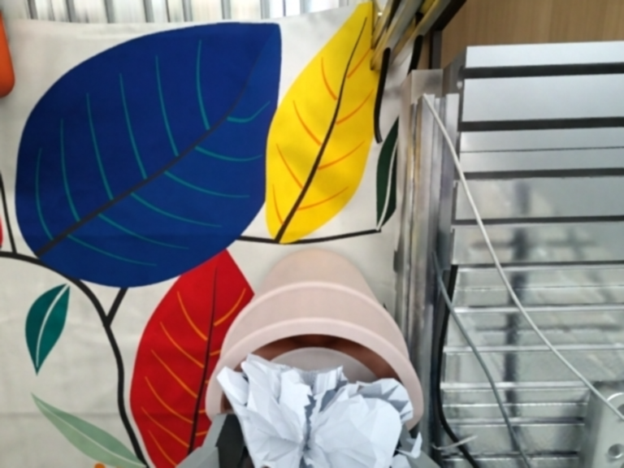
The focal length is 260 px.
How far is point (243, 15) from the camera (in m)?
0.266
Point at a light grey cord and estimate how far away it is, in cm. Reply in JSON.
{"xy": [503, 275], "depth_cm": 19.9}
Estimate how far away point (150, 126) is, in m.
0.284
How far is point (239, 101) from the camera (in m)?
0.278
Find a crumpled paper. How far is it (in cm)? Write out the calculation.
Position in the image: (295, 420)
Endpoints: (234, 410), (412, 410)
Size in the image = 412 - 234 = 178 px
True size ≈ 6.9 cm
Depth = focal length × true size / size in the image = 260 × 6.9 / 178 = 10.1 cm
